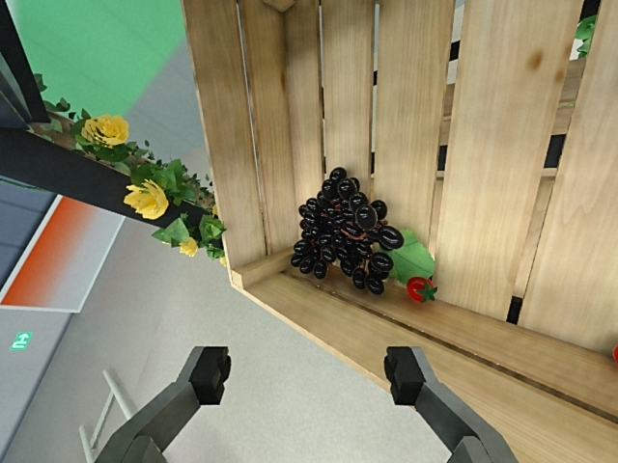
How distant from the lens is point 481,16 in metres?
0.169

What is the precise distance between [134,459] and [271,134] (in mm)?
323

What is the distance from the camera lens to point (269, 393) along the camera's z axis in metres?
1.196

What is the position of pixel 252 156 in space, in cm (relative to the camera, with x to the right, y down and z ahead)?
(-7.7, -10.2, 29.6)

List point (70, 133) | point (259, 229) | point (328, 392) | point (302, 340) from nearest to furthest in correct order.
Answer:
point (70, 133) → point (259, 229) → point (328, 392) → point (302, 340)

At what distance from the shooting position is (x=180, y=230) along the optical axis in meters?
0.248

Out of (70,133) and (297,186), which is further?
(297,186)

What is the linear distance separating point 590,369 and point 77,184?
431 millimetres

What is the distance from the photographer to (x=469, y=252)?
0.213 m

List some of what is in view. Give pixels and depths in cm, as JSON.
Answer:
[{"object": "small tomato", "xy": [417, 291], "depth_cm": 22.7}]

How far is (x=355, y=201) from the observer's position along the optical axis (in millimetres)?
221

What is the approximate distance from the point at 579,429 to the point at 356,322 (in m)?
0.142

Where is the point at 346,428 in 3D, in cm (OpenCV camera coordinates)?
(15.8, 83.9, 92.4)

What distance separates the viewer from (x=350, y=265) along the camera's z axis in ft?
0.892

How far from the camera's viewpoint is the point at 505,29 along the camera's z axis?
0.162 m

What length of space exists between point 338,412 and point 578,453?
43.02 inches

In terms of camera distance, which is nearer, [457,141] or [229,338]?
[457,141]

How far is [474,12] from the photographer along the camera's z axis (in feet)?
0.561
